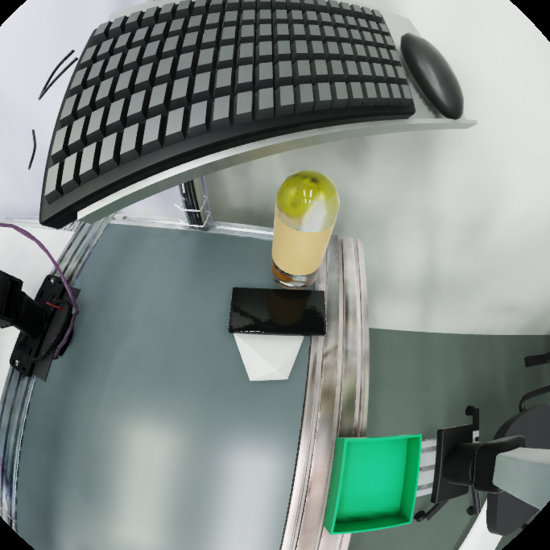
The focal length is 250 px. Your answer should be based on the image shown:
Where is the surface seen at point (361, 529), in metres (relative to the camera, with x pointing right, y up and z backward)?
(0.106, -0.304, -0.175)

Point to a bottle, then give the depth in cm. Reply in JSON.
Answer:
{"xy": [310, 223], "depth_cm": 25.7}

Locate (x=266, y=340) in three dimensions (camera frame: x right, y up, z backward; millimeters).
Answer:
(-11, -89, -333)

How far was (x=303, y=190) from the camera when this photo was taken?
242 mm

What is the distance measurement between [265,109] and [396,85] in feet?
0.314

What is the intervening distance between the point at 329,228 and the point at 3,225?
1.644ft

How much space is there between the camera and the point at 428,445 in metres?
0.257

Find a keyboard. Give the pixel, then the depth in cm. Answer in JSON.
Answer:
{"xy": [257, 65], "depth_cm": 10.3}

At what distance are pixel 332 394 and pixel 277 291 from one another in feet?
0.549

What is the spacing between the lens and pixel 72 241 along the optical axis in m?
0.422

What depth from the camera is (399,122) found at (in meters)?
0.132

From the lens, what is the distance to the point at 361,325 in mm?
371

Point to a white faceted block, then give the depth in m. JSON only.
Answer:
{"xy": [261, 361], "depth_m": 0.307}

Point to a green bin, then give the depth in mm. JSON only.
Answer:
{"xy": [369, 483], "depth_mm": 231}

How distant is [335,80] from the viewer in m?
0.111

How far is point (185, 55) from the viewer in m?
0.088

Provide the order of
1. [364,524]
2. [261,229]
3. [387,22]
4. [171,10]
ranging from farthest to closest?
1. [261,229]
2. [364,524]
3. [387,22]
4. [171,10]

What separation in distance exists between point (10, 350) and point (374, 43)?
2.236ft

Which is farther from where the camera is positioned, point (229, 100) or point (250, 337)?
point (250, 337)

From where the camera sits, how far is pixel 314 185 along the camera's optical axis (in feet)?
0.790

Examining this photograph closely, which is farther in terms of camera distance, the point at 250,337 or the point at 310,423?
the point at 250,337

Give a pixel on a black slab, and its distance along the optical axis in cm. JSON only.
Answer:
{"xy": [253, 310], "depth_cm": 34.8}
